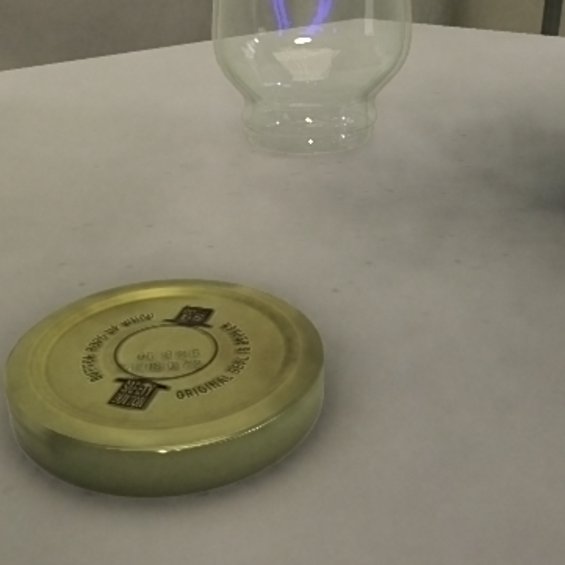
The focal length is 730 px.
Depth to the gold lid seen at x=110, y=413, please.
Options: 13.0 cm | 6.6 cm
Answer:
13.0 cm
farther from camera: the surface at x=298, y=548 or the surface at x=398, y=295?
Options: the surface at x=398, y=295 | the surface at x=298, y=548
Answer:
the surface at x=398, y=295
Am I right that the surface at x=119, y=312 is closer to the camera than the surface at x=43, y=406, or not?
Options: Yes | No
Answer:
No
What is the direct line distance between the gold lid seen at x=110, y=413 and the surface at x=431, y=404?
Options: 6.5 cm | 10.4 cm | 4.0 cm
Answer:
6.5 cm
The surface at x=298, y=548 and the surface at x=43, y=406: distance?
Options: 1.7 cm | 5.2 cm | 3.0 cm
Answer:
5.2 cm
In this picture, how far from the camera is the surface at x=357, y=204?
Options: 16.4 cm | 25.5 cm | 39.7 cm | 10.5 cm
Answer:
25.5 cm
How far away from the viewer does the surface at x=97, y=64 sit?
Options: 52.3 cm | 83.6 cm
Answer:
52.3 cm
Determine the distance from the surface at x=398, y=295 to the surface at x=97, y=64.
Options: 40.4 cm | 82.6 cm
Answer:
40.4 cm
